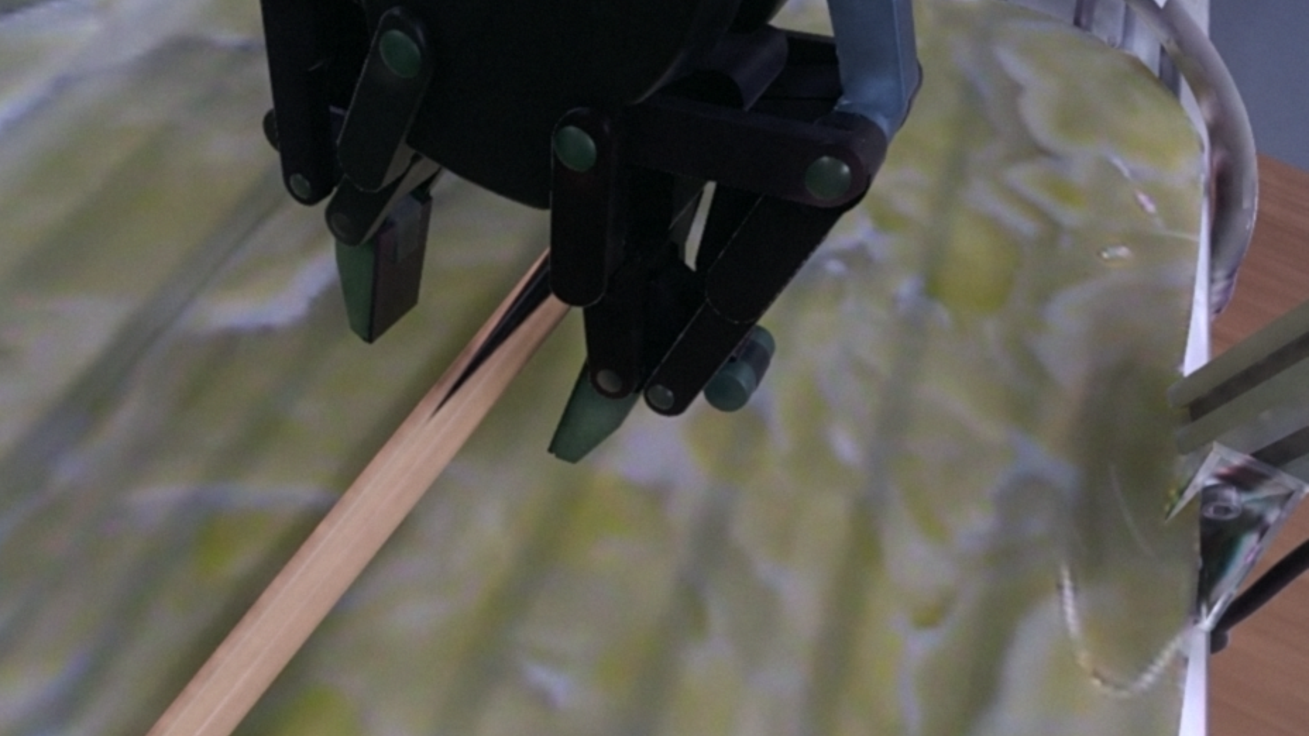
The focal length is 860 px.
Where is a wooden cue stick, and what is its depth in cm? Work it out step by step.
Pixel: (395, 482)
Opposite edges: (304, 544), (351, 582)
Apparent size = sqrt((351 - 304)^2 + (582 - 544)^2) = 60 px
Actual size ≈ 1.4 cm
Distance = focal length * actual size / apparent size = 860 * 1.4 / 60 = 20.1 cm
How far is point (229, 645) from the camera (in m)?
0.185
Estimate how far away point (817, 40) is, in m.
0.146
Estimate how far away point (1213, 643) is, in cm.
29.5
